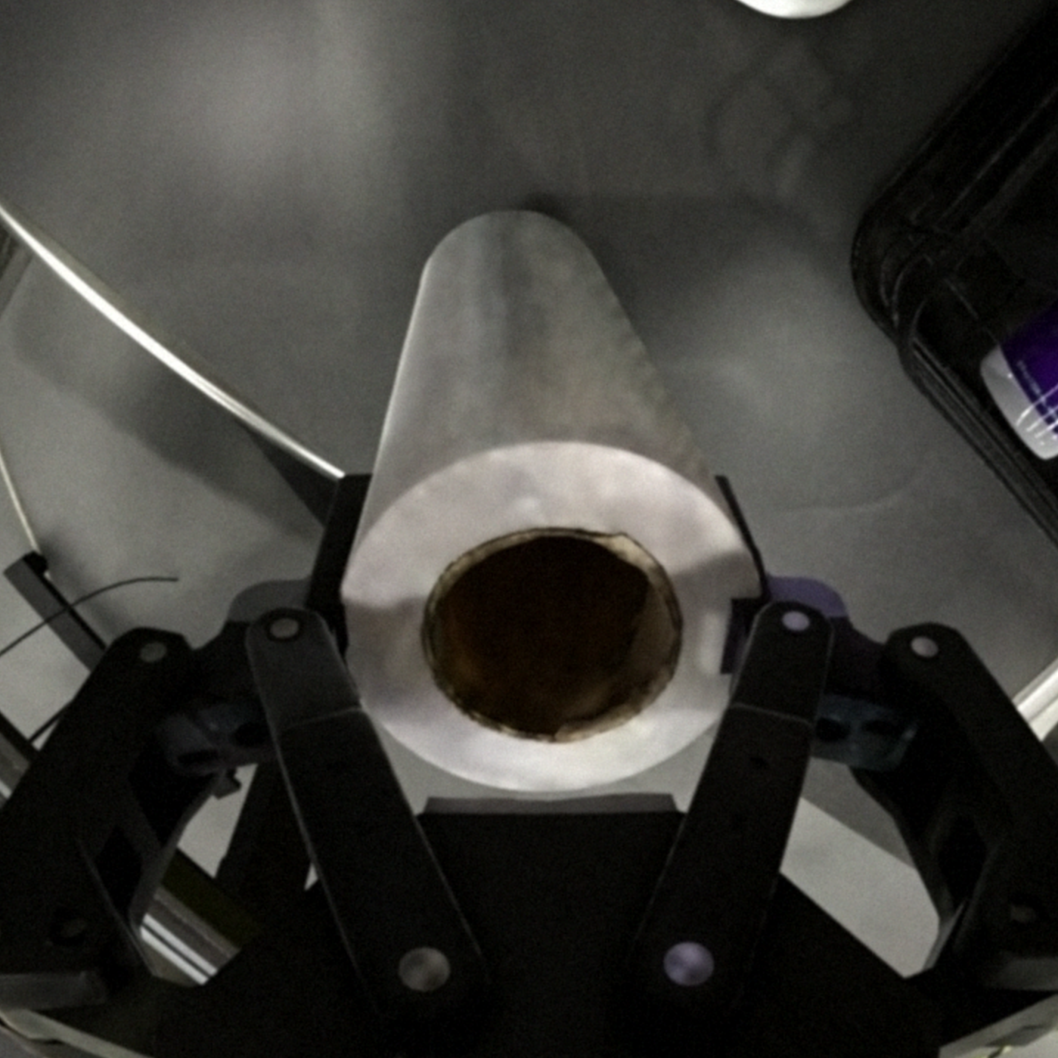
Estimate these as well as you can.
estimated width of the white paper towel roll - 6 cm
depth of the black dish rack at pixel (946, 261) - 23 cm
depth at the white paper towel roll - 16 cm
